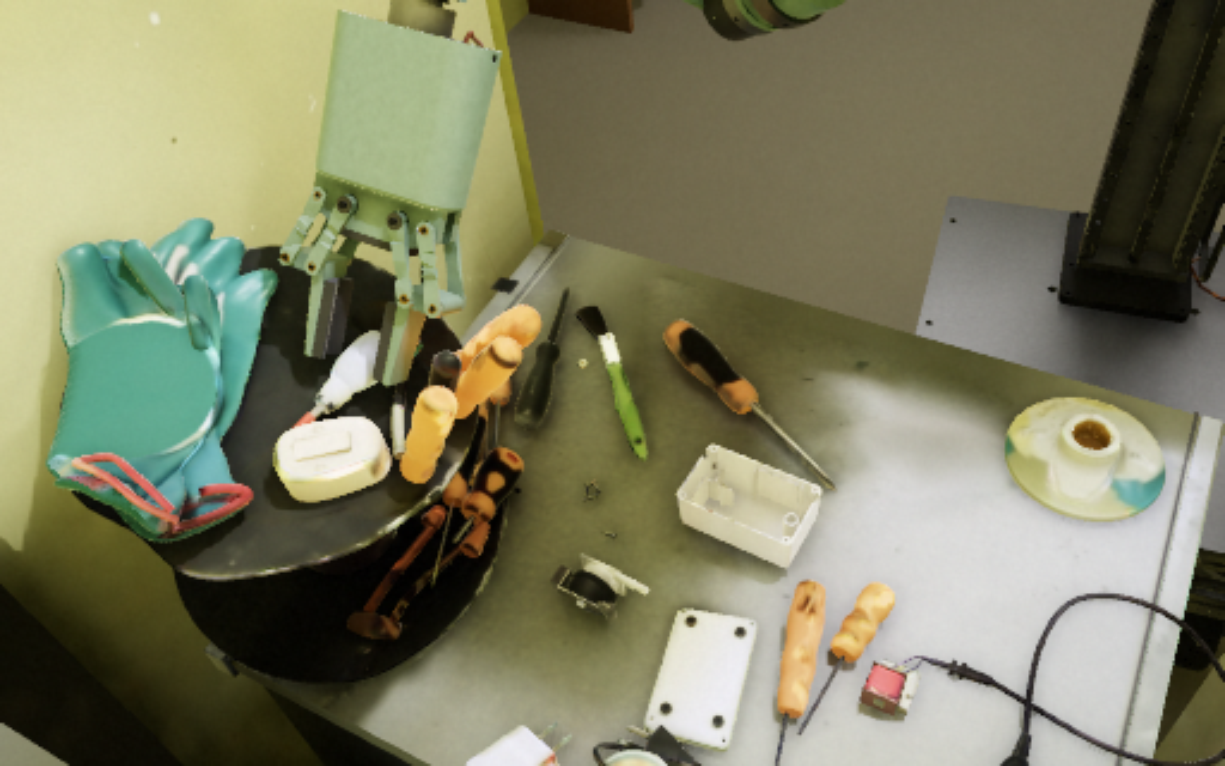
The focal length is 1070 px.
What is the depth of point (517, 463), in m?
0.834
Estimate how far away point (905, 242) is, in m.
2.185
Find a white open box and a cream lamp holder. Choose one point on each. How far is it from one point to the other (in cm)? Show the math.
White open box: pixel (709, 494), depth ≈ 81.9 cm
Cream lamp holder: pixel (1087, 465), depth ≈ 78.7 cm
Gap in the image plane ≈ 27.6 cm
Depth gap = 81.9 − 78.7 = 3.2 cm
Straight-line distance = √(gap in the image plane² + depth gap²) = √(27.6² + 3.2²) = 27.8 cm
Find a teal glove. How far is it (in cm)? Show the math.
Pixel: (116, 436)
Opposite edges: (67, 382), (217, 390)
Span in pixels = √((217 − 67)² + (390 − 382)²) = 150 px
True span ≈ 9.5 cm
Depth = focal length × true span / span in pixels = 1070 × 9.5 / 150 = 67.8 cm
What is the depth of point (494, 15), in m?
1.010
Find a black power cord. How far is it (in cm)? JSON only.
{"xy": [963, 671], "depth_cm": 70.6}
